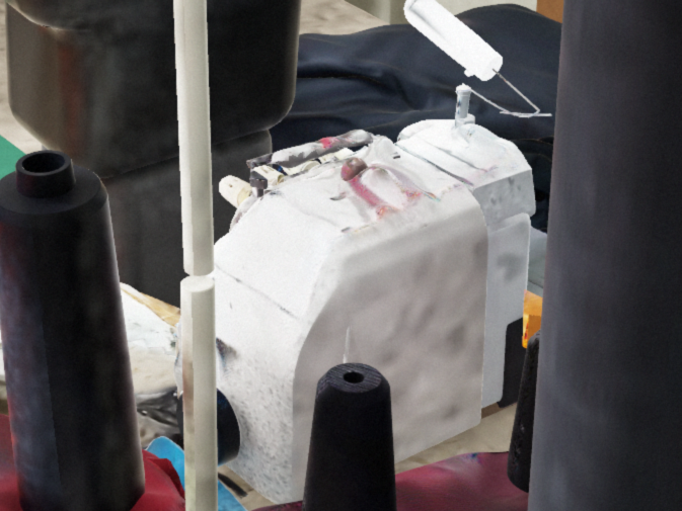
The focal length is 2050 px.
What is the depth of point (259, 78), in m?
1.750
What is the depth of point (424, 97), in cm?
235.5
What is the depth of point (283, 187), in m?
1.395
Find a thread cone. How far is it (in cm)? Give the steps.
Location: (78, 480)
Opposite edges: (2, 352), (127, 336)
Size in the image = sqrt((127 - 2)**2 + (352 - 336)**2) = 126 px
Real size ~ 6.4 cm
Distance from the camera = focal length * real size / size in the image = 2050 * 6.4 / 126 = 104.1 cm
